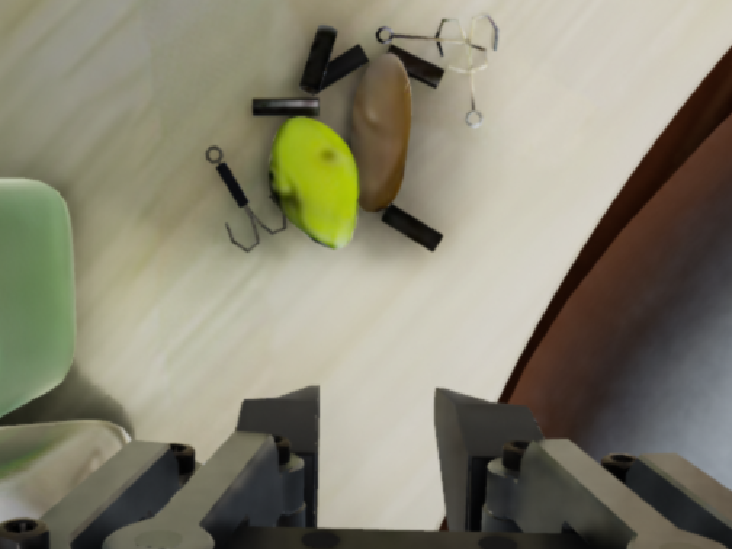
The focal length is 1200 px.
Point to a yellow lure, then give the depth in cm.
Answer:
(315, 206), 29.1 cm

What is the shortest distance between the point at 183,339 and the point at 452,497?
12.8 cm

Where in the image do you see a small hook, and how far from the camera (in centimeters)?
(240,198), 29.8 centimeters

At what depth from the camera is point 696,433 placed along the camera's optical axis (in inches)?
13.08

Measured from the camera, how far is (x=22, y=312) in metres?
0.262

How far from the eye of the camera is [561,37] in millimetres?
299

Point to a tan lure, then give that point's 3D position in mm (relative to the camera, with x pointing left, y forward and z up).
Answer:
(378, 105), at (-3, 290, 41)

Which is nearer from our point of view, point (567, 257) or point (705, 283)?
point (567, 257)

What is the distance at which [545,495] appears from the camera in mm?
150

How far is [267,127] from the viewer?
300mm

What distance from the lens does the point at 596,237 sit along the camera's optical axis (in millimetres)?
580

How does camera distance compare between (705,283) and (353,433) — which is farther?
(705,283)

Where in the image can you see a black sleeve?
[392, 218]

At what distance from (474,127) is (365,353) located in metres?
0.063

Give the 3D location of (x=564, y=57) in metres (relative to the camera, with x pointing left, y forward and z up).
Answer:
(-0.049, 0.299, 0.054)

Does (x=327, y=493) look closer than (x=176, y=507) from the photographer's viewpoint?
No

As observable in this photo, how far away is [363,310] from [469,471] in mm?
134

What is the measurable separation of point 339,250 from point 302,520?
0.144 m

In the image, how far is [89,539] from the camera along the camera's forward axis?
0.124 metres

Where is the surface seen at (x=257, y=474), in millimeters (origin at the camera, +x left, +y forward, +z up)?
(13, 146, -24)

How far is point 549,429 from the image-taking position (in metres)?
0.403
